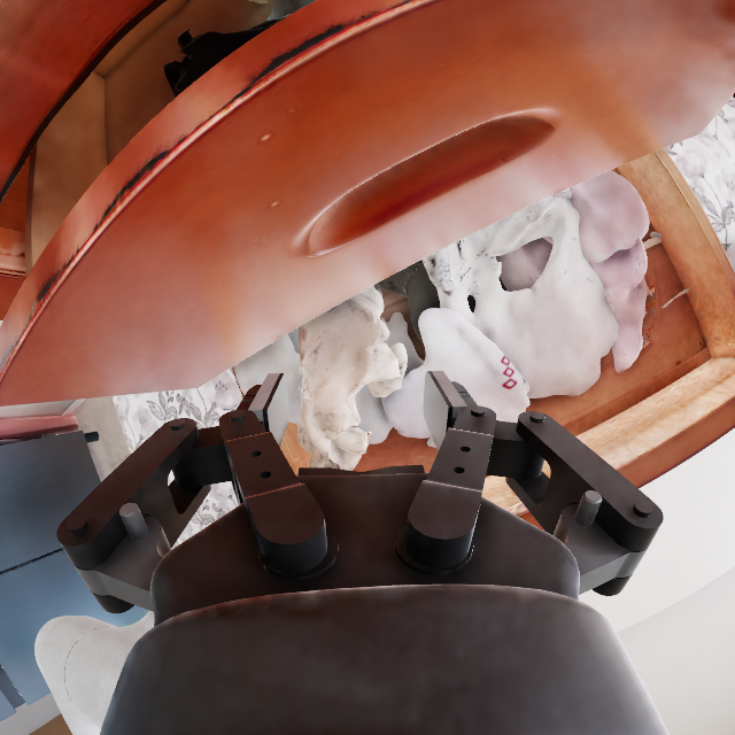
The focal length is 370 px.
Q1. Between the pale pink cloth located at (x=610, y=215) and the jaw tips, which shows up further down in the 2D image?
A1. The jaw tips.

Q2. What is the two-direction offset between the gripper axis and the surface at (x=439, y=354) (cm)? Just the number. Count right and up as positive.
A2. (5.7, -1.3)

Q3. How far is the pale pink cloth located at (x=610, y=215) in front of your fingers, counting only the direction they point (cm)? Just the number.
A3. 9.2

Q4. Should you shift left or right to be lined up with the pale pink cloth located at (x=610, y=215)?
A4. right

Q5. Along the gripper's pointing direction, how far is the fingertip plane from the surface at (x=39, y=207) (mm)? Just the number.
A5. 25

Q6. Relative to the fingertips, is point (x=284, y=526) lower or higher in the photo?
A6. Lower.

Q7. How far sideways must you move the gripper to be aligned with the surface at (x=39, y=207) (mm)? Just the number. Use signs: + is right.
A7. -174

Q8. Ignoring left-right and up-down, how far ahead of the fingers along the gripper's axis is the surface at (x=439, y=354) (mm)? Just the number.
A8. 91

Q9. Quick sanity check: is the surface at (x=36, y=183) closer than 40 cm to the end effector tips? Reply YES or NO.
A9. YES.

